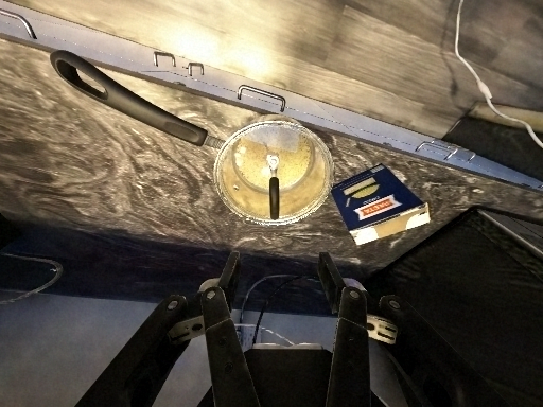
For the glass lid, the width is 16.1 cm.
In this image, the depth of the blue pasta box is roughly 30.3 cm.
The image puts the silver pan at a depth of 15.0 cm.
